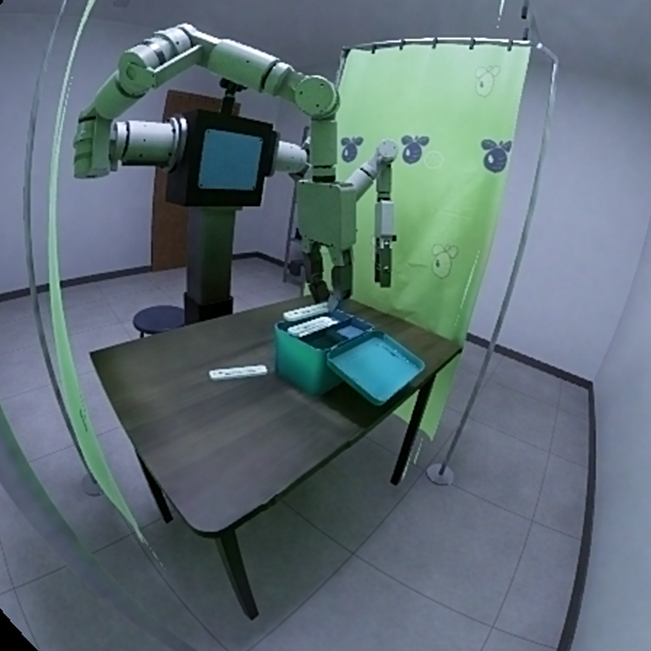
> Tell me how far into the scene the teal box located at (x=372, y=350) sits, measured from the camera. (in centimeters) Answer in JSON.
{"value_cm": 79.4}
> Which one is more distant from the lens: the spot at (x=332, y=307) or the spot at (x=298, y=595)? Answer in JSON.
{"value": "spot at (x=298, y=595)"}
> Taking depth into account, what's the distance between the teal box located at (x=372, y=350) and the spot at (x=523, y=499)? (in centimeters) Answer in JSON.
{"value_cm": 125.7}
